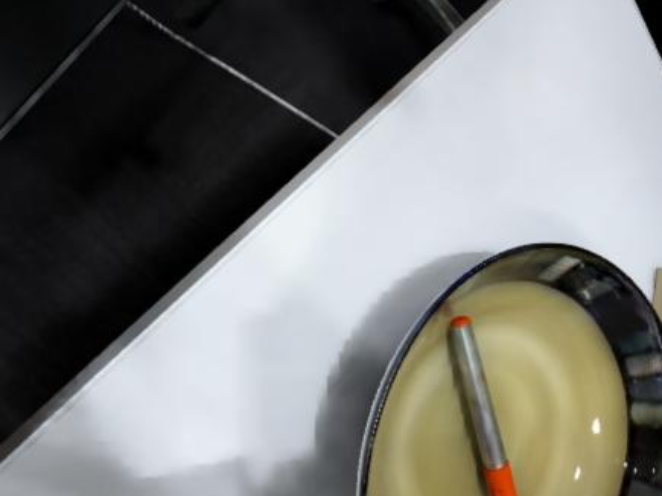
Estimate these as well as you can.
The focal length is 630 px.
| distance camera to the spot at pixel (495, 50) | 33.8 centimeters. |
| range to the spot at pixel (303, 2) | 109.5 centimeters. |
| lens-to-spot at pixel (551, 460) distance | 32.8 centimeters. |
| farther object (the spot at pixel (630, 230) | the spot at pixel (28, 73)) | The spot at pixel (630, 230). |
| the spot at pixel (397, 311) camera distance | 30.4 centimeters. |
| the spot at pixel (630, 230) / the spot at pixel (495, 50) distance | 14.8 centimeters. |
